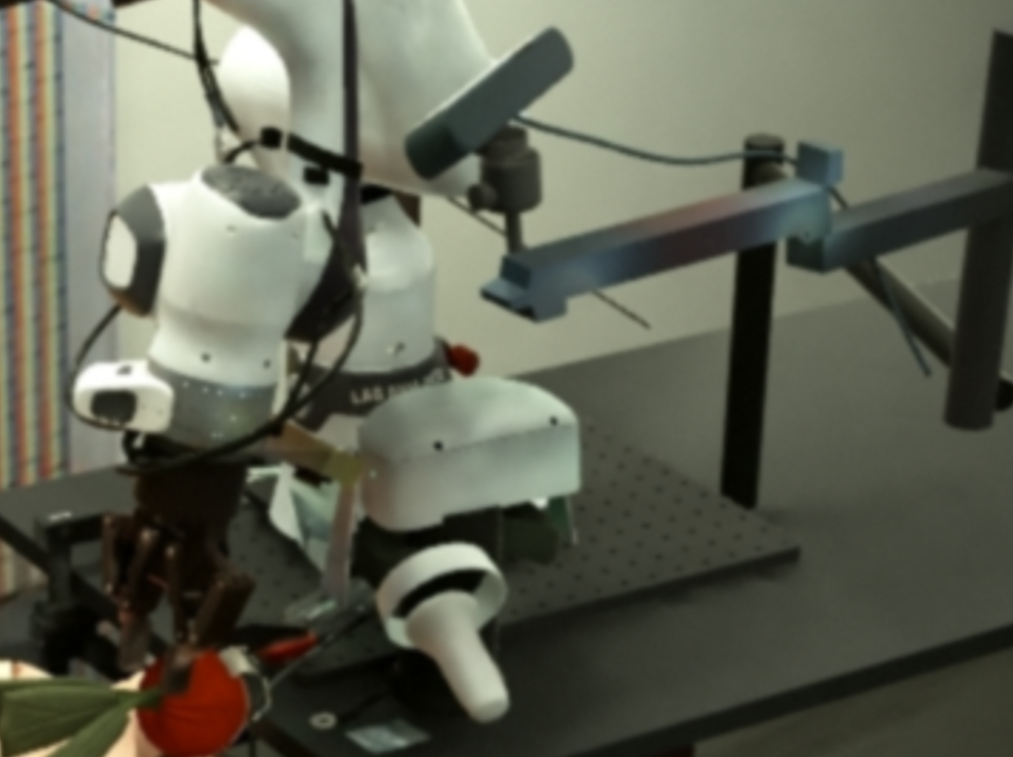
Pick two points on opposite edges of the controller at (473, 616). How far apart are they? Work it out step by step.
Physical size: about 7.3 cm
Opposite edges: (433, 657), (504, 585)
Size in pixels = sqrt((504 - 433)^2 + (657 - 585)^2) = 101 px
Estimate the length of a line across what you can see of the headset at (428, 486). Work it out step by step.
Physical size: about 21.7 cm
Opposite edges: (289, 514), (578, 457)
Size in pixels = sqrt((578 - 289)^2 + (514 - 457)^2) = 295 px
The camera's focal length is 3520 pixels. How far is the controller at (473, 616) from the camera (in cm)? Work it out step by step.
Depth = focal length * physical size / size in pixels = 3520 * 7.3 / 101 = 254.4 cm
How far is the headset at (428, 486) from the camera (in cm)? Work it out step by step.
Depth = focal length * physical size / size in pixels = 3520 * 21.7 / 295 = 258.9 cm
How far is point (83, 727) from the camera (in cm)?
237.5
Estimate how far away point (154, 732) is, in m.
2.414
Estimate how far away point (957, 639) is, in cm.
268.7
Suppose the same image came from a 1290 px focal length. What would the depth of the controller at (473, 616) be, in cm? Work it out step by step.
Depth = focal length * physical size / size in pixels = 1290 * 7.3 / 101 = 93.2 cm
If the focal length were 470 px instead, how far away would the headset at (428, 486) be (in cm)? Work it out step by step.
Depth = focal length * physical size / size in pixels = 470 * 21.7 / 295 = 34.6 cm
